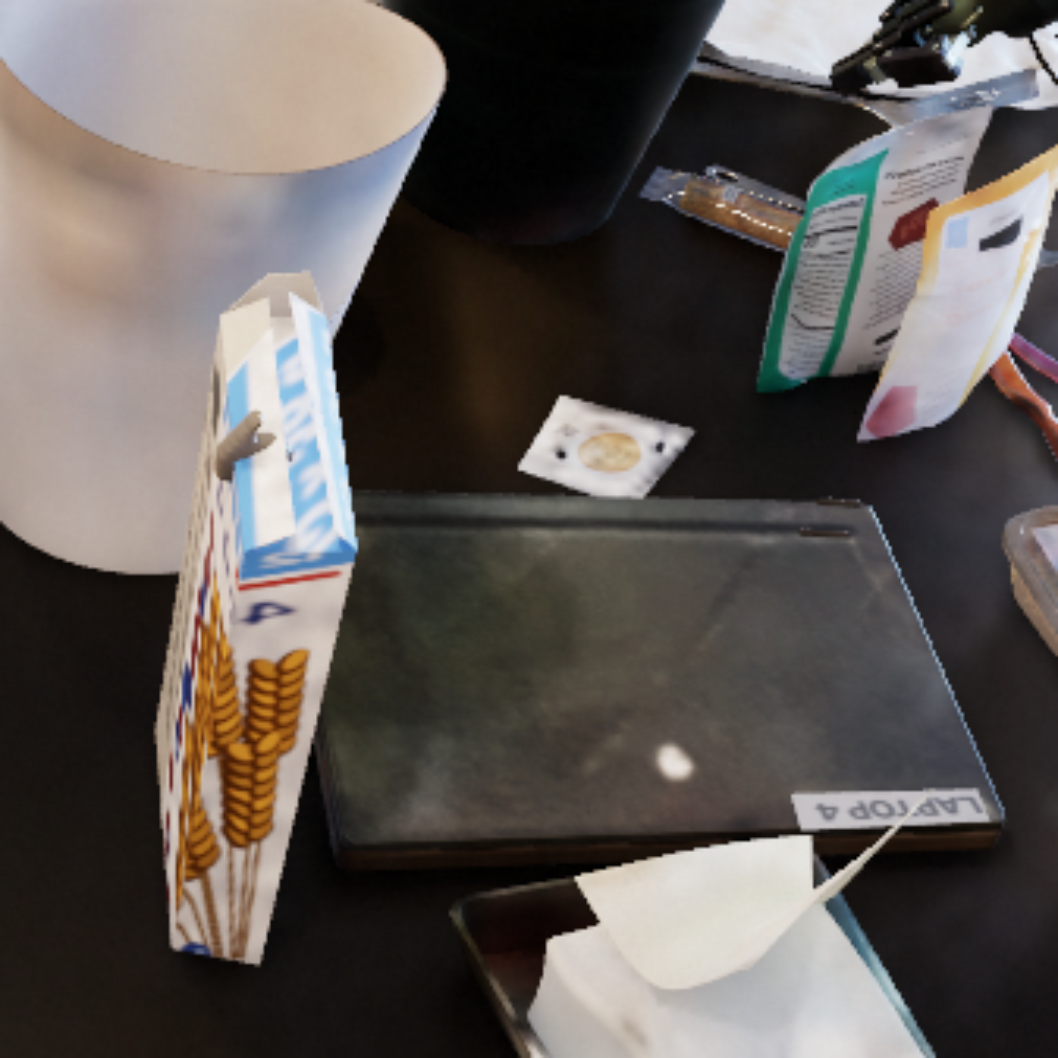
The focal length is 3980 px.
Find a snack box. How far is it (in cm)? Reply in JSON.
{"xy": [233, 798], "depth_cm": 202.9}
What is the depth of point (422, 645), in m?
2.301
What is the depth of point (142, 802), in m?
2.174
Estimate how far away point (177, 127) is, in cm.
232.0
